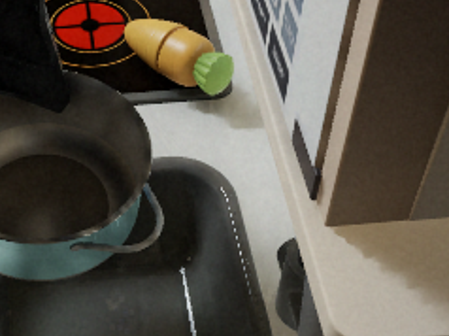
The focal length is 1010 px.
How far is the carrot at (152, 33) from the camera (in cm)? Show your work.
True size ≈ 3.0 cm
Opposite edges: (138, 56), (161, 20)
Apparent size = sqrt((161 - 138)^2 + (56 - 20)^2) = 43 px
Distance from the camera = focal length * true size / apparent size = 1010 * 3.0 / 43 = 70.5 cm
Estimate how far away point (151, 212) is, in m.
0.671
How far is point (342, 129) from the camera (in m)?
0.266
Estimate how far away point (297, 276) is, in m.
0.539
